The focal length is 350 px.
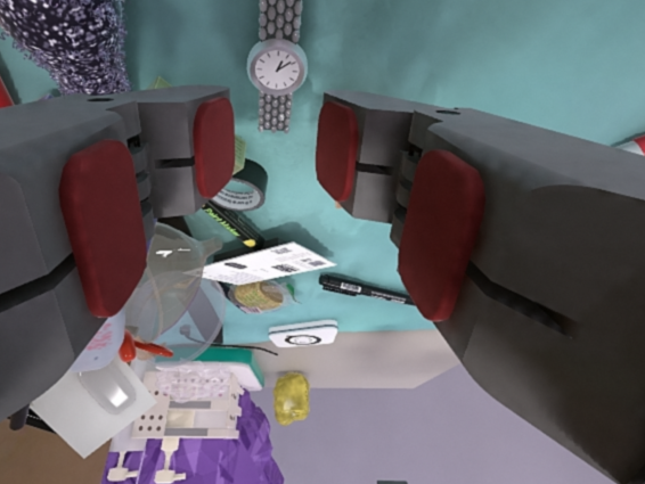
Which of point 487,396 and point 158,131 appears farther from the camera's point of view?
point 487,396

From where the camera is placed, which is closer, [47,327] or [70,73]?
[47,327]

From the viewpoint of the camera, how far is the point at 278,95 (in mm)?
155

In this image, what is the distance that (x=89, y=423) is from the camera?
0.238 m

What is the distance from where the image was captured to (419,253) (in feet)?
0.236

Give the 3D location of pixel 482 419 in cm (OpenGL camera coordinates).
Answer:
(69.4, -77.7, -170.6)

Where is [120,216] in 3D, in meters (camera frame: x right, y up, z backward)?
(-0.038, 0.005, -0.060)

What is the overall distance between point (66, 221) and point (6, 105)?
6.49 inches

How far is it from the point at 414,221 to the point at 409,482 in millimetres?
1813

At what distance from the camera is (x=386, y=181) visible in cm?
10.4

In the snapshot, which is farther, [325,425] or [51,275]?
[325,425]

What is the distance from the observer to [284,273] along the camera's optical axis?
320mm

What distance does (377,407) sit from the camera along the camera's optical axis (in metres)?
1.689

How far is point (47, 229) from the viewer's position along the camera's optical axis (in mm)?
44

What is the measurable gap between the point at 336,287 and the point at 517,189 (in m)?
0.305

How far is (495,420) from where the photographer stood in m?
1.709

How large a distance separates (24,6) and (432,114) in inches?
4.79
